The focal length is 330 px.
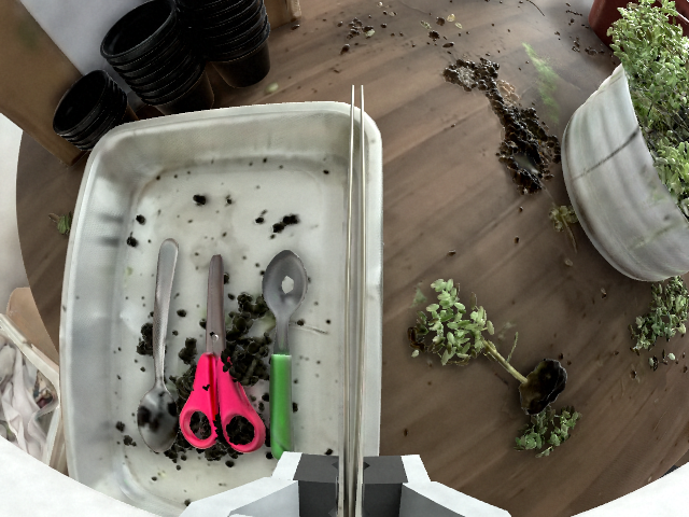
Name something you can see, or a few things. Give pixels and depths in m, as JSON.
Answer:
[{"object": "rooted green cutting", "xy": [546, 385], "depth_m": 0.174}, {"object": "tweezers", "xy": [357, 416], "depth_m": 0.073}, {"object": "pink handled scissors", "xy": [237, 396], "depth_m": 0.190}]

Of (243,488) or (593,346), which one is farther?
(593,346)

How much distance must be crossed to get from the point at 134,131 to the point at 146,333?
0.470ft

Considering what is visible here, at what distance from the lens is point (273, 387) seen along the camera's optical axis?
7.52 inches

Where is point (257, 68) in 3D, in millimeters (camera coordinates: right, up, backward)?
(-70, 153, -230)

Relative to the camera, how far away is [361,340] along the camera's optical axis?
3.01 inches

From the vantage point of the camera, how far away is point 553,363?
182mm

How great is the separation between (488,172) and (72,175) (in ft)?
1.240

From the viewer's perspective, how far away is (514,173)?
0.221 m

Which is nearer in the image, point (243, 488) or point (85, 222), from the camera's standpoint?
point (243, 488)

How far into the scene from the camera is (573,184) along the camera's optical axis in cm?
20.2

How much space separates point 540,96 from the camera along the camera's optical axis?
0.793 ft

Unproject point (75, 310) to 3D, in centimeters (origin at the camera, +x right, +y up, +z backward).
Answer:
(-18.5, -3.6, -17.3)

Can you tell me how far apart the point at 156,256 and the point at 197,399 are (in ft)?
0.352

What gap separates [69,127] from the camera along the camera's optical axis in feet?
0.612

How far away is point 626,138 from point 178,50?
0.289m

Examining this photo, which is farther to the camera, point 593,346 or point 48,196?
point 48,196

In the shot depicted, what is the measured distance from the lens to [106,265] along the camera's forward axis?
20.6 cm
